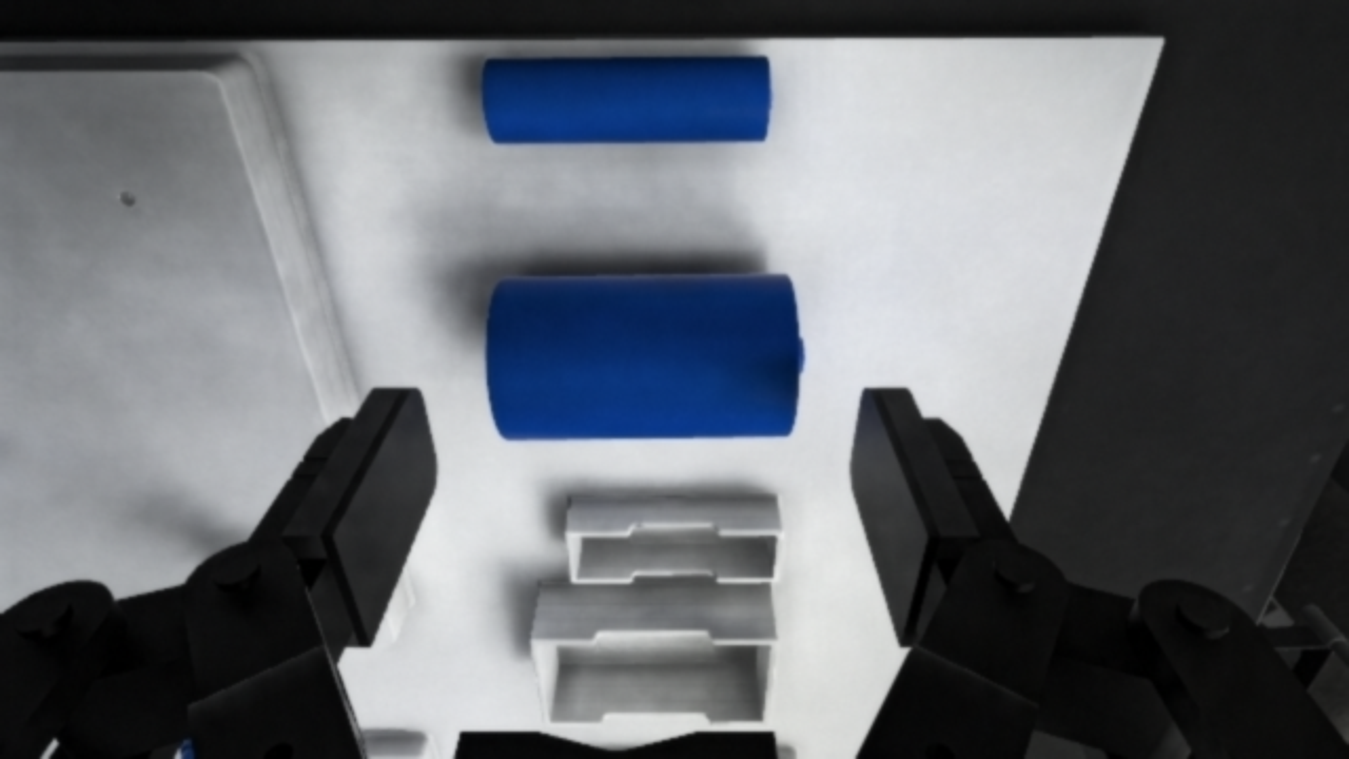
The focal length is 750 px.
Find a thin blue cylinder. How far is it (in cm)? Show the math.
Location: (633, 93)
Edges: (483, 101), (771, 98)
Size in pixels = √((771 − 483)² + (101 − 98)²) = 288 px
Real size ≈ 4.9 cm
Distance from the camera = focal length × real size ÷ size in pixels = 750 × 4.9 ÷ 288 = 12.8 cm
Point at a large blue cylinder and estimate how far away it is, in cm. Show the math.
Location: (749, 338)
Edges: (485, 359), (805, 355)
Size in pixels = √((805 − 485)² + (359 − 355)²) = 320 px
Real size ≈ 5.8 cm
Distance from the camera = focal length × real size ÷ size in pixels = 750 × 5.8 ÷ 320 = 13.6 cm
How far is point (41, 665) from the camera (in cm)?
7.8
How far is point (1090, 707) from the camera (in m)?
0.087
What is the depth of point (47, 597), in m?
0.083
